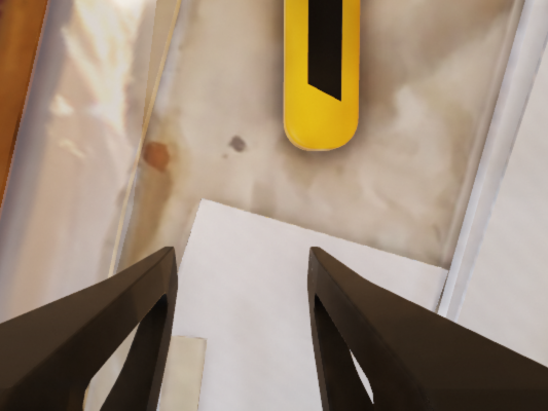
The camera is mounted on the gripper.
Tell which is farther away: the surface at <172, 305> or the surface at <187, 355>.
The surface at <187, 355>, I'd say.
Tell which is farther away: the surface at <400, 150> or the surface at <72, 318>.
The surface at <400, 150>, I'd say.
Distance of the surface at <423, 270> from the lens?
Looks like 166mm.
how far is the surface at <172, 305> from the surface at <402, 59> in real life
125mm or so.
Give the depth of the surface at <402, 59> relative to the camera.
The surface at <402, 59> sits about 162mm away.
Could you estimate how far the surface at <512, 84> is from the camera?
Its depth is about 158mm.
